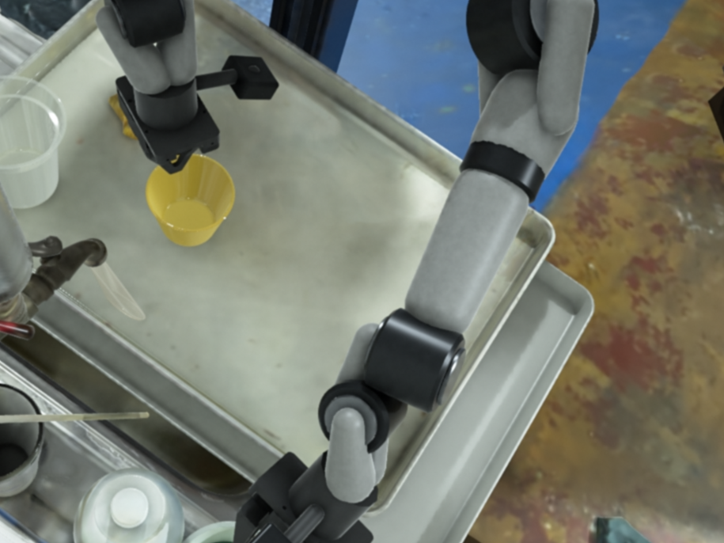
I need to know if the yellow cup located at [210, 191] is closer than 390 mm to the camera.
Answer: no
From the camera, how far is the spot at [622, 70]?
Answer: 2196 mm
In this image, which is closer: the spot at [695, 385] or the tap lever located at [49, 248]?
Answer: the tap lever located at [49, 248]
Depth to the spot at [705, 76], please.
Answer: 2241 mm
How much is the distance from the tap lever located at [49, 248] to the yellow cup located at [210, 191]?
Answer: 230 mm
